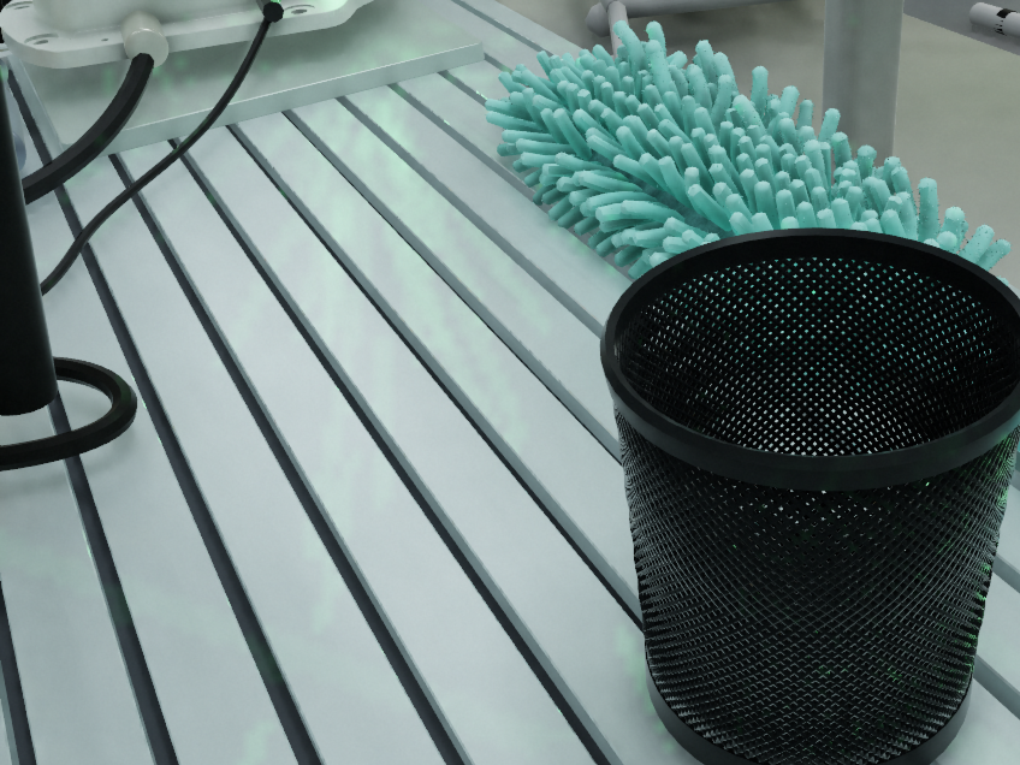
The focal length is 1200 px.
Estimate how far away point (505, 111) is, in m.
0.539
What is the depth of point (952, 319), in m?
0.264
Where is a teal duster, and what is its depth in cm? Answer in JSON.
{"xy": [621, 138], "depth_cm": 46.2}
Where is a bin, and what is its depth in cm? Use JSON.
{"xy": [864, 644], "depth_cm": 23.2}
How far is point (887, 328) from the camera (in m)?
0.277
